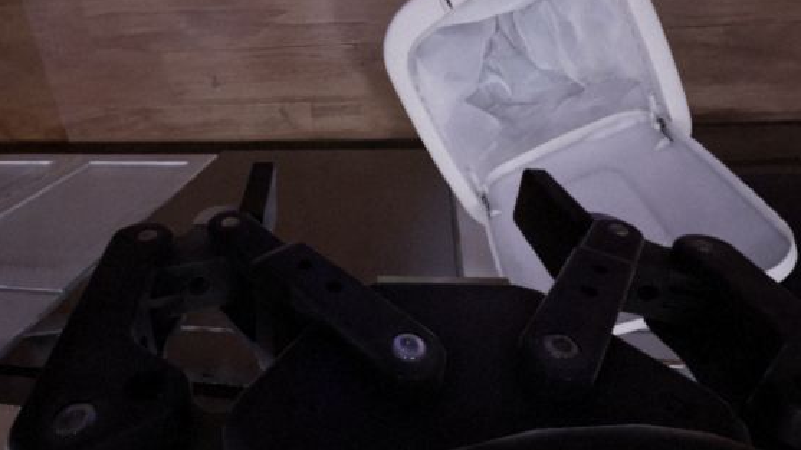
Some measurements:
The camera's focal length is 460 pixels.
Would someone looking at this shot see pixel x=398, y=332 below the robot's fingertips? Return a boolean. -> true
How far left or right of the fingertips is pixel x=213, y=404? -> left: 6.0 inches
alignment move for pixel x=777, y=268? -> right: 14.3 inches and down: 6.6 inches
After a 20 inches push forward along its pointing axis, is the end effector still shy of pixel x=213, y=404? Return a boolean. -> false
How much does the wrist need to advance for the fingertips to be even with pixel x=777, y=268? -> 5.9 inches
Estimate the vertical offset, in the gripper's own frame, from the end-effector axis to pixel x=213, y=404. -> down: 14.7 inches
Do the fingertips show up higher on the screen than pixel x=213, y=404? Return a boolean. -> true
